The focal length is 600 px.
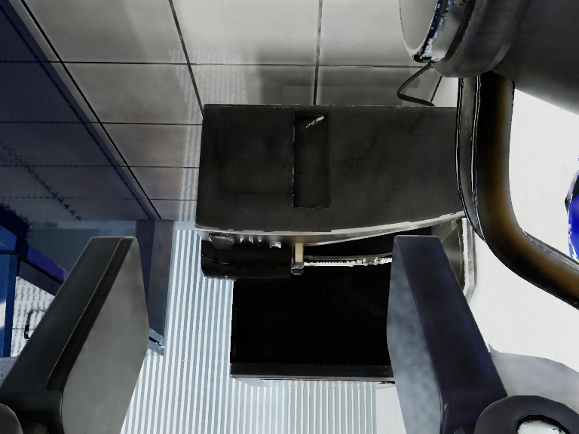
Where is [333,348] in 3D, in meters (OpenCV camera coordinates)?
(0.069, 0.206, 0.936)

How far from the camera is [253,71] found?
0.958 meters

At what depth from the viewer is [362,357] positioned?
932mm

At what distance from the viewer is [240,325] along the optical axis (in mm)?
948

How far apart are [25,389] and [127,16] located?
84.8 centimetres

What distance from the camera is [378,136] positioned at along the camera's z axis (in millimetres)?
808

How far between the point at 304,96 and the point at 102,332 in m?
0.975

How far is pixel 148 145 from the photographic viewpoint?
122.0cm

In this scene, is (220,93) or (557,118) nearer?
(557,118)

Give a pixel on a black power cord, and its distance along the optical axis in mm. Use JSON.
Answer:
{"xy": [422, 101], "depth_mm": 872}

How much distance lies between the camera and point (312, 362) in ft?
3.051

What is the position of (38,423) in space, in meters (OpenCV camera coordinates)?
(-0.027, 0.022, 0.063)

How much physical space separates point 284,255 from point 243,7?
0.344 metres

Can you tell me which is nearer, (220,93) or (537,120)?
(537,120)

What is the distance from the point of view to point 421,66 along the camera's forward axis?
935mm

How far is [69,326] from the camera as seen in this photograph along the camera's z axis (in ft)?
0.243

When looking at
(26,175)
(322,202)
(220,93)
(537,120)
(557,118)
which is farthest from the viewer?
(220,93)

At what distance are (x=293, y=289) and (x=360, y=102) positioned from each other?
0.346 metres
